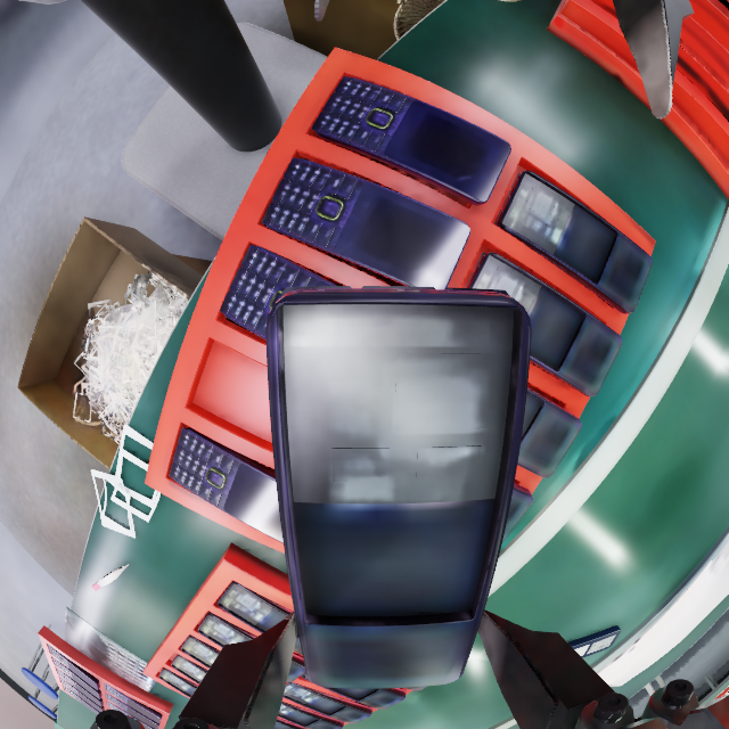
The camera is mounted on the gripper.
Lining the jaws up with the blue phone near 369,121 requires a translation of 4mm to the left and 252mm up.
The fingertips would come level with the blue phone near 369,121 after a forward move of 76mm.
